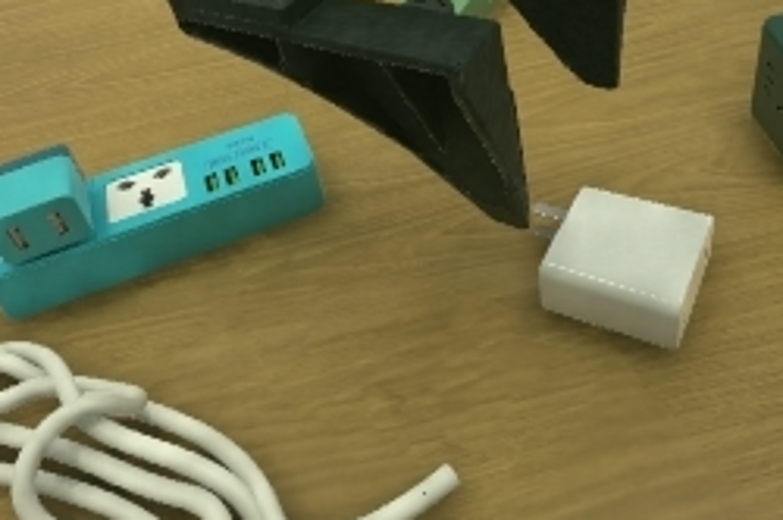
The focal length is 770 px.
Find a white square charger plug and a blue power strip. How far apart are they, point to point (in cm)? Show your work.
White square charger plug: pixel (609, 267), depth ~ 28.9 cm
Blue power strip: pixel (164, 208), depth ~ 35.1 cm
Gap in the image plane ~ 18.9 cm
Depth gap = 35.1 - 28.9 = 6.2 cm
Total distance = sqrt(gap in the image plane**2 + depth gap**2) = sqrt(18.9**2 + 6.2**2) = 19.9 cm
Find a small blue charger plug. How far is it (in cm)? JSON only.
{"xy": [17, 192], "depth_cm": 32.9}
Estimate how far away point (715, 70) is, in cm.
42.1
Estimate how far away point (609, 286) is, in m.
0.284
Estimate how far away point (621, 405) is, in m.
0.276
